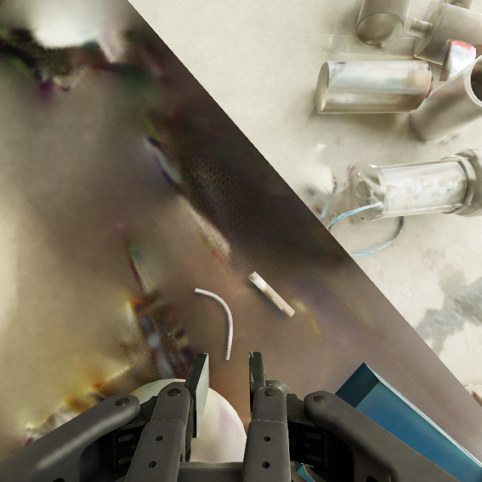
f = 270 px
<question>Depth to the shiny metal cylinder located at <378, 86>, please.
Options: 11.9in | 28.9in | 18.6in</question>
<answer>28.9in</answer>
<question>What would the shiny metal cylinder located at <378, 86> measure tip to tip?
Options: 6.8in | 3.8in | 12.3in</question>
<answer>12.3in</answer>
